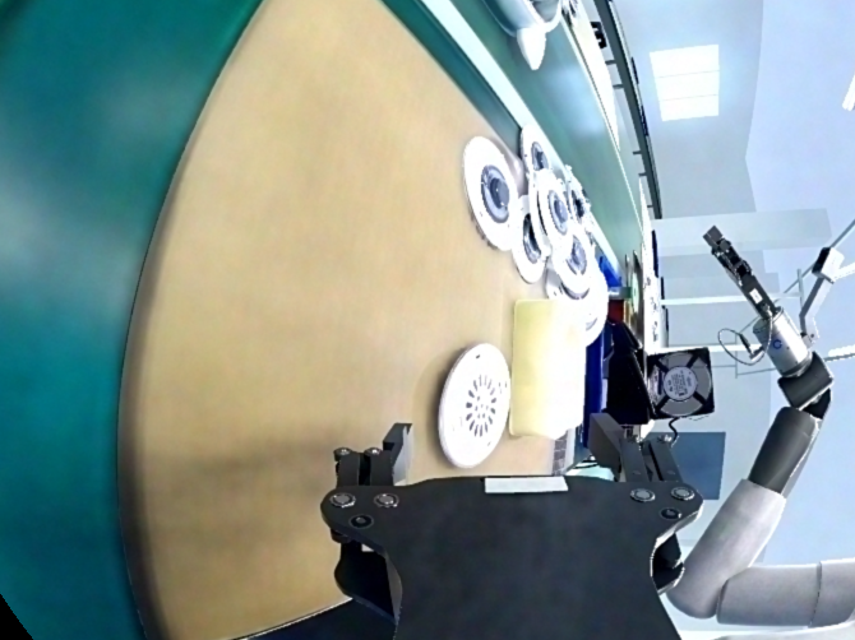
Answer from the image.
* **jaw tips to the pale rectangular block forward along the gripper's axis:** 17 centimeters.
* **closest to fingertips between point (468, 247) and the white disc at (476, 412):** The white disc at (476, 412).
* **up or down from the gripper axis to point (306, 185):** In the end effector's frame, the vertical direction toward point (306, 185) is up.
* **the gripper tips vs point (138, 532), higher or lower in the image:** Higher.
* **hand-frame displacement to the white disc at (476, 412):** Left by 1 centimeter, down by 3 centimeters and forward by 11 centimeters.
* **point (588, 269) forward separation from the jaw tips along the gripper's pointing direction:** 31 centimeters.
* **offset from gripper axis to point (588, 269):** Right by 12 centimeters and up by 7 centimeters.
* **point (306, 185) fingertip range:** 13 centimeters.
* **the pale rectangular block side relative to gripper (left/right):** Right.
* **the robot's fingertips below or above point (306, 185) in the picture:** Below.
